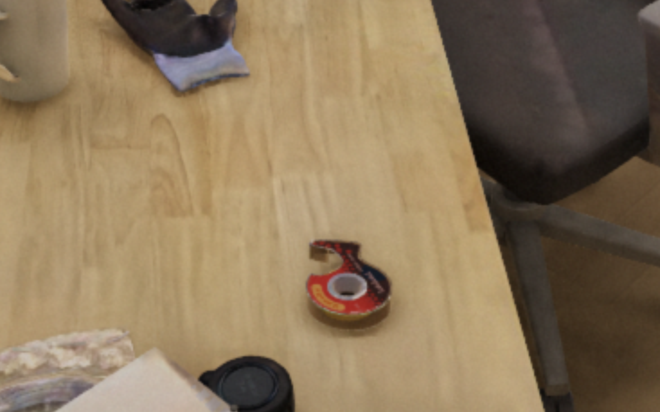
The photo places the tape dispenser at pixel [364, 301] at a depth of 1.1 m.
The distance from the camera to the mug at pixel [17, 40] is 1.3 m.
Between the black glove at pixel [155, 20] and the grey chair at pixel [626, 72], the one that comes first in depth is the black glove.
Taking depth into account, the black glove at pixel [155, 20] and the grey chair at pixel [626, 72] are 0.6 m apart.
Between the point at [475, 137] and the point at [114, 294], the lens is nearest to the point at [114, 294].
When the point at [454, 8] and the point at [432, 339] are compared by distance to the camera, the closer is the point at [432, 339].
The real-world distance between the mug at pixel [17, 40] and the point at [277, 308] is approximately 0.4 m.
